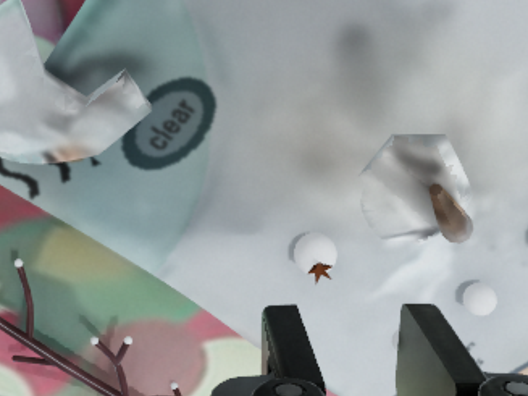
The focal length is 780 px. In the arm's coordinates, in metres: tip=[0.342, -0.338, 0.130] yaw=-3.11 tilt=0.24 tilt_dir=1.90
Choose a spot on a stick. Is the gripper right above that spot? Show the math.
Stick: pixel (460, 228)
Spot straight below the gripper: (285, 198)
Gap right in the image ≈ 0.041 m
Gap up in the image ≈ 0.002 m
Image right, in the arm's axes = (cos(yaw), sin(yaw)) = (cos(-3.11), sin(-3.11)) = (-1.000, -0.032)
Image up, in the arm's axes = (-sin(yaw), cos(yaw)) = (0.032, -1.000)
Move = gap right · image right + gap up · image up = 0.041 · (-1.000, -0.032) + 0.002 · (0.032, -1.000) = (-0.041, -0.003) m
New position = tip + move = (0.342, -0.338) + (-0.041, -0.003) = (0.301, -0.341) m
Distance to move = √((-0.041)² + (-0.003)²) = 0.041 m
Lined up (within 0.02 m)? 0.041 ≥ 0.02, so no
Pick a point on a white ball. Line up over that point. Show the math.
White ball: pixel (310, 249)
Spot straight below the gripper: (285, 198)
Gap right in the image ≈ 0.007 m
Gap up in the image ≈ -0.013 m
Image right, in the arm's axes = (cos(yaw), sin(yaw)) = (cos(-3.11), sin(-3.11)) = (-1.000, -0.032)
Image up, in the arm's axes = (-sin(yaw), cos(yaw)) = (0.032, -1.000)
Move = gap right · image right + gap up · image up = 0.007 · (-1.000, -0.032) + (-0.013) · (0.032, -1.000) = (-0.007, 0.013) m
New position = tip + move = (0.342, -0.338) + (-0.007, 0.013) = (0.335, -0.325) m
Distance to move = √((-0.007)² + 0.013²) = 0.015 m
Lined up already (within 0.02 m)? 0.015 < 0.02, so yes
